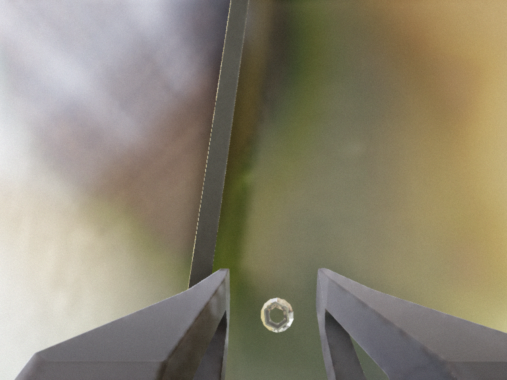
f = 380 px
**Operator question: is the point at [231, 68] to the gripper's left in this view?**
yes

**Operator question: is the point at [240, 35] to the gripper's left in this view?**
yes

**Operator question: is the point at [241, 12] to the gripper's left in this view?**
yes

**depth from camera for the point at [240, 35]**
0.132 m

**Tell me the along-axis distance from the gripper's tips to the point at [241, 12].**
0.041 m

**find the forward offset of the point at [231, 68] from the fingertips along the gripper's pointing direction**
0.029 m

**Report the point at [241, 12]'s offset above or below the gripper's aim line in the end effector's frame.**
0.086 m up

